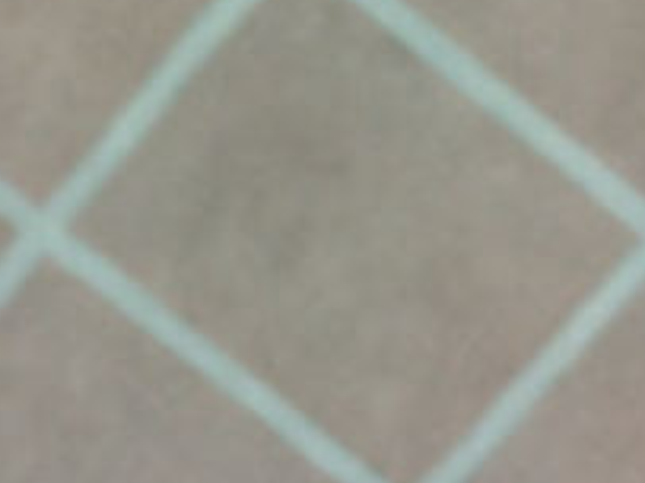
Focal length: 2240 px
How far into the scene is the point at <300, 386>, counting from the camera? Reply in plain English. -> 0.227 meters, roughly.
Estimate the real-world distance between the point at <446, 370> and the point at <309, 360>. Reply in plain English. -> Looks like 0.014 meters.
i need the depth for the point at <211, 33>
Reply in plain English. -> Roughly 0.217 meters from the viewpoint.
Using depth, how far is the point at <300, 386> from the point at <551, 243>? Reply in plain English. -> About 0.029 meters.
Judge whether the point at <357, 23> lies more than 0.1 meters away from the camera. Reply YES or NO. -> YES.
